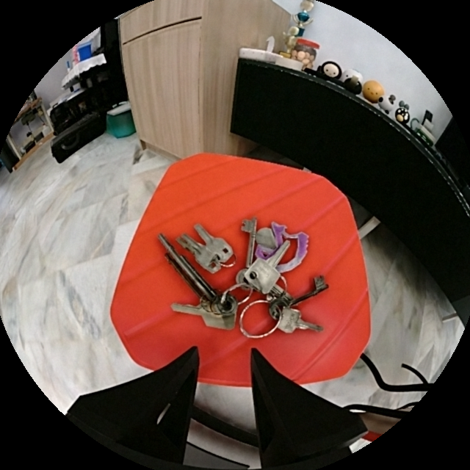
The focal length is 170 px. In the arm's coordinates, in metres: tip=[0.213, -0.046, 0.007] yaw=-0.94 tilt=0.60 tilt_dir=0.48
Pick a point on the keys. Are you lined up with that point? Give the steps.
Keys: pixel (219, 313)
Spot straight below the gripper: (222, 347)
Error right in the image ≈ -0.004 m
Error up in the image ≈ 0.029 m
Image right, in the arm's axes = (cos(yaw), sin(yaw)) = (cos(-0.94), sin(-0.94)) = (0.590, -0.808)
Image up, in the arm's axes = (-sin(yaw), cos(yaw)) = (0.808, 0.590)
Move = error right × image right + error up × image up = -0.004 × (0.590, -0.808) + 0.029 × (0.808, 0.590) = (0.021, 0.020) m
Goal = tip + move = (0.213, -0.046) + (0.021, 0.020) = (0.234, -0.026) m
Length of the move = √(0.021² + 0.020²) = 0.029 m
Lined up (within 0.02 m)? 0.029 ≥ 0.02, so no
